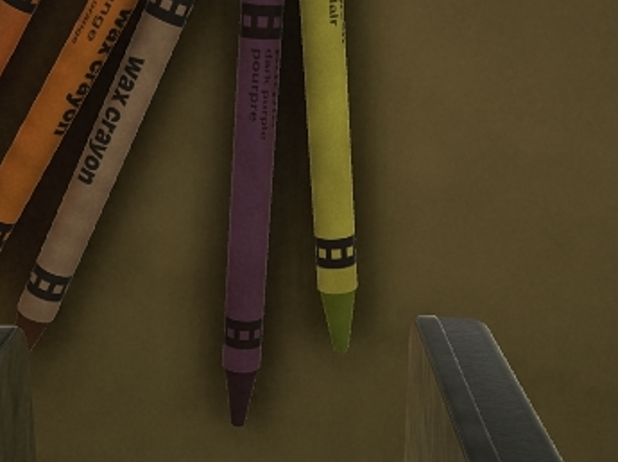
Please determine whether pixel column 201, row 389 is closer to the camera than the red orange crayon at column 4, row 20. No
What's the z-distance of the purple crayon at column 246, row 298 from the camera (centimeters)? That's 19.4 cm.
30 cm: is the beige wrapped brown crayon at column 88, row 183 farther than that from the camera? No
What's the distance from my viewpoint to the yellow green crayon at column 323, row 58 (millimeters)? Around 180 mm.
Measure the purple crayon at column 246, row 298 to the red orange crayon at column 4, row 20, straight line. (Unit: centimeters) It's about 6.9 cm.
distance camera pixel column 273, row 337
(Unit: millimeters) Roughly 206 mm.
